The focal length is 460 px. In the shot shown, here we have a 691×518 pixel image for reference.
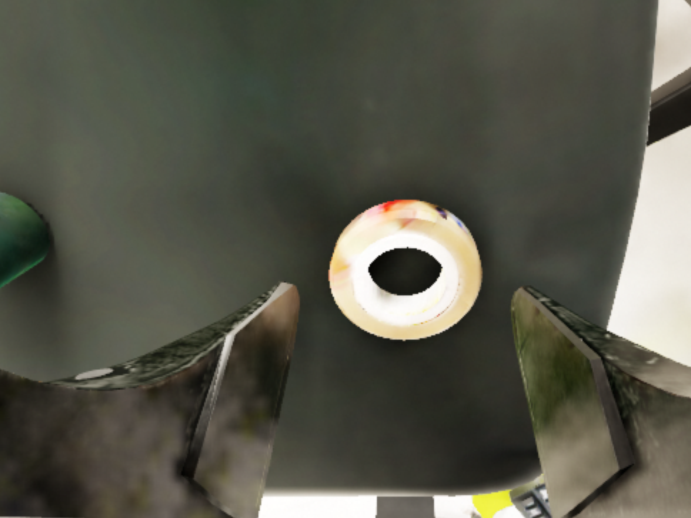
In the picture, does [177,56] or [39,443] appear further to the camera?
[177,56]

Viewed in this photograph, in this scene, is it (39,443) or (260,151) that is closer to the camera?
(39,443)

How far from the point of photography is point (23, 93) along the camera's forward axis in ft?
0.498

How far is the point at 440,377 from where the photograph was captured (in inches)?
7.41

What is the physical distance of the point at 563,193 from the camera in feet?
0.465

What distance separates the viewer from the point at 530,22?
11.9 cm

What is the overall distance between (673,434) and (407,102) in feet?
0.351

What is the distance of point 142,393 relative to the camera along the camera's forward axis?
0.071 meters

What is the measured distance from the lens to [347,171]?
15.2 cm

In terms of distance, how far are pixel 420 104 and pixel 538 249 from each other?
0.209 ft

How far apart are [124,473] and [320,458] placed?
15.9cm

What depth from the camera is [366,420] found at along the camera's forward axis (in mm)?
201

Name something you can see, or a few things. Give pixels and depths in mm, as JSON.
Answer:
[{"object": "beige tape roll", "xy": [440, 226], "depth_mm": 140}]

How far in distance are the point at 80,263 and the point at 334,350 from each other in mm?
102

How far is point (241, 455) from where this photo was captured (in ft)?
0.352

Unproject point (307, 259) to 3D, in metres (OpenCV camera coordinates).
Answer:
(-0.013, 0.000, 0.170)

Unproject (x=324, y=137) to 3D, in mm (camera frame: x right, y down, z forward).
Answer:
(-6, -39, 147)

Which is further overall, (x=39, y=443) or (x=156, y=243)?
(x=156, y=243)
